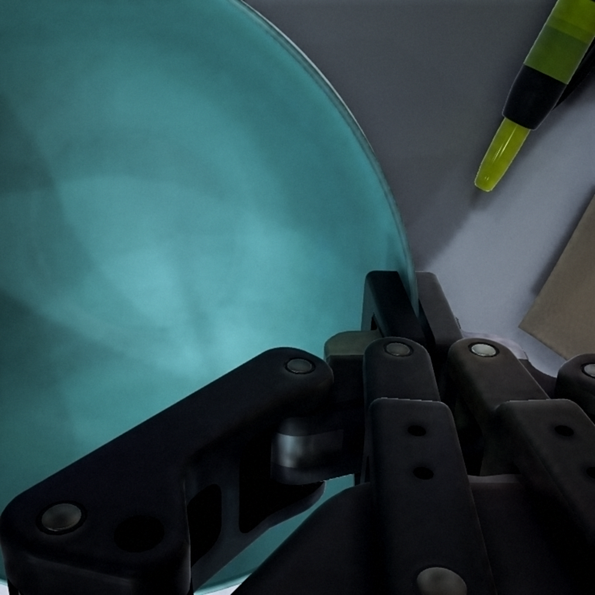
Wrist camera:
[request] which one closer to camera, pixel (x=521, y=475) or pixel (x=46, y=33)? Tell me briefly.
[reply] Pixel (x=521, y=475) is nearer.
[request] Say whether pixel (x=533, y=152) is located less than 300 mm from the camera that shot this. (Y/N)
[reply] Y
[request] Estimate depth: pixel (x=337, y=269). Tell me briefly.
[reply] About 206 mm.
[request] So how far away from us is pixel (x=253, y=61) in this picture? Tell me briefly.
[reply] Pixel (x=253, y=61) sits about 181 mm away.
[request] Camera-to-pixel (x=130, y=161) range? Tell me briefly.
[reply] 214 mm from the camera.
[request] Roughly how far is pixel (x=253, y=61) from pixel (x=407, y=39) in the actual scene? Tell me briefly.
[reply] Estimated: 46 mm.
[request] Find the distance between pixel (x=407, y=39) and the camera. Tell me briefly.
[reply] The depth is 198 mm.
